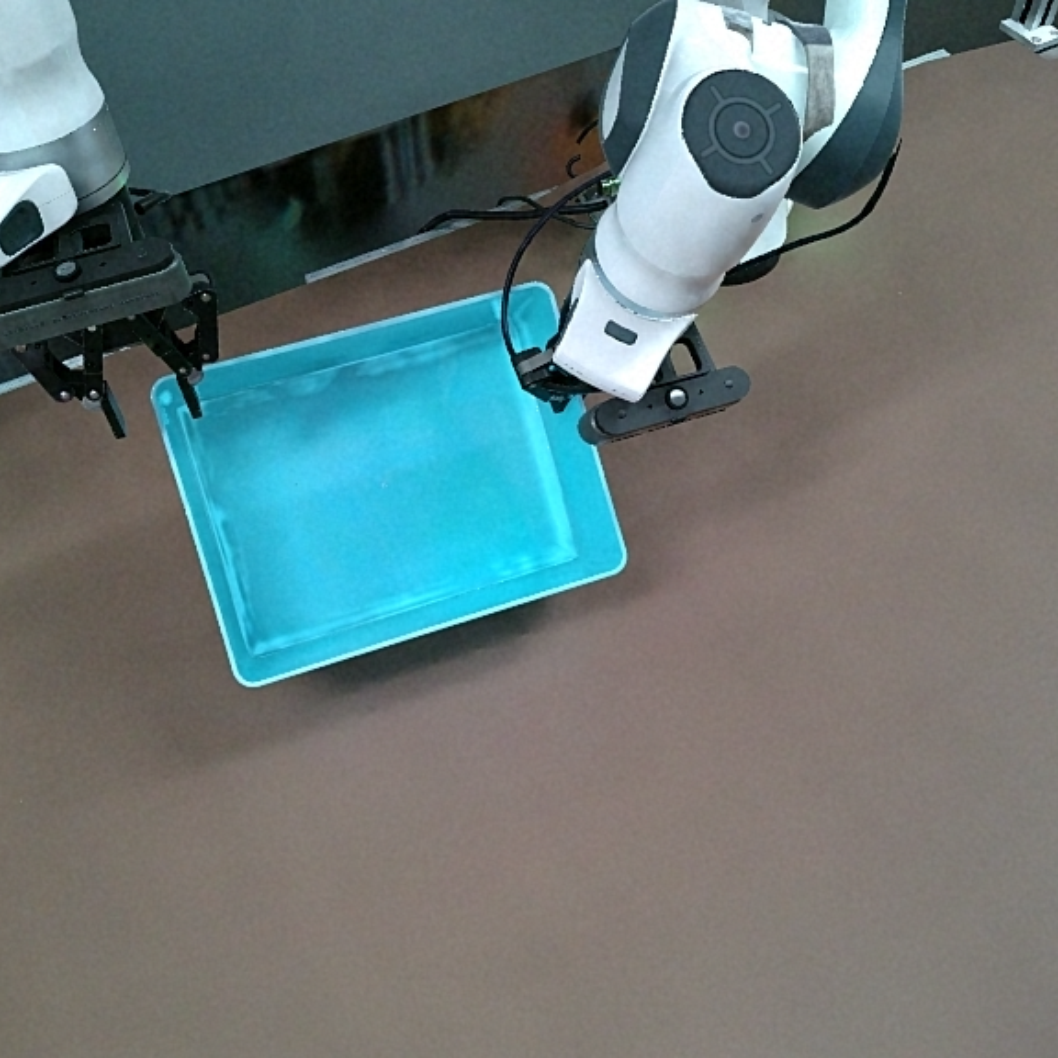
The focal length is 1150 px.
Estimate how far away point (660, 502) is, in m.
1.106
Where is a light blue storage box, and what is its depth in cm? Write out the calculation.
Pixel: (430, 511)
Opposite edges: (346, 330), (436, 629)
Apparent span = sqrt((436 - 346)^2 + (629 - 330)^2) = 312 px
Real span ≈ 24.4 cm
Depth = focal length * real span / apparent span = 1150 * 24.4 / 312 = 89.9 cm
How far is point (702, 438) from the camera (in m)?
1.154
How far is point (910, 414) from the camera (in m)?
1.166
